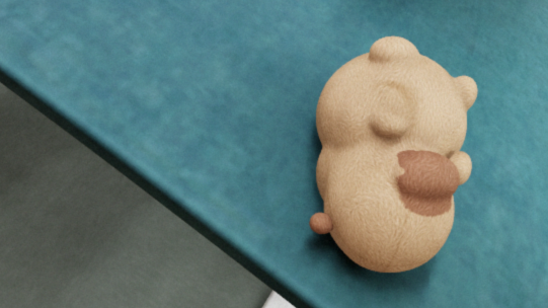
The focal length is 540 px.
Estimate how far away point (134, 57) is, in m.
0.532
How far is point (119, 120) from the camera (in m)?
0.492
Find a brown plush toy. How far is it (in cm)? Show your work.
Location: (400, 198)
Edges: (384, 272), (401, 37)
Size in the image = sqrt((401 - 384)^2 + (272 - 37)^2) = 236 px
Real size: about 20.4 cm
Depth = focal length * real size / size in the image = 540 * 20.4 / 236 = 46.7 cm
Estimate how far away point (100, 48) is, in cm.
52.5
